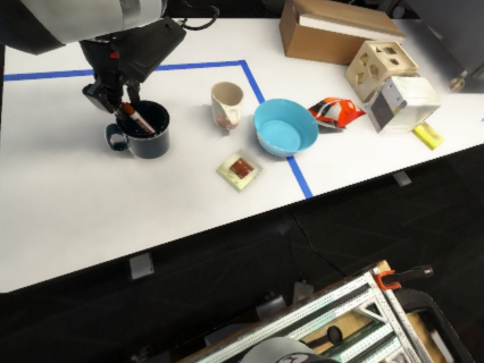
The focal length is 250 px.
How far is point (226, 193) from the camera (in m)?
0.585
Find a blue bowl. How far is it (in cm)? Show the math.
Position in the image: (278, 131)
Opposite edges: (273, 98), (297, 152)
Size in pixels = √((297 − 273)² + (152 − 98)²) = 59 px
Physical size ≈ 16.2 cm
Distance from the camera = focal length × physical size ÷ size in pixels = 250 × 16.2 ÷ 59 = 68.6 cm
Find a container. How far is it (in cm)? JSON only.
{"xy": [422, 98], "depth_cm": 71.6}
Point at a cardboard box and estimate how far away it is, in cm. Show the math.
Position in the image: (310, 38)
Opposite edges: (334, 64), (347, 4)
Size in pixels = √((347 − 334)² + (64 − 4)²) = 61 px
Physical size ≈ 21.9 cm
Distance from the camera = focal length × physical size ÷ size in pixels = 250 × 21.9 ÷ 61 = 89.8 cm
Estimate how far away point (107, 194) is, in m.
0.523
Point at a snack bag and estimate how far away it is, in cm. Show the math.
Position in the image: (338, 115)
Opposite edges: (326, 97), (346, 125)
Size in pixels = √((346 − 326)² + (125 − 97)²) = 34 px
Physical size ≈ 10.5 cm
Distance from the camera = focal length × physical size ÷ size in pixels = 250 × 10.5 ÷ 34 = 77.2 cm
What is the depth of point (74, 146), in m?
0.559
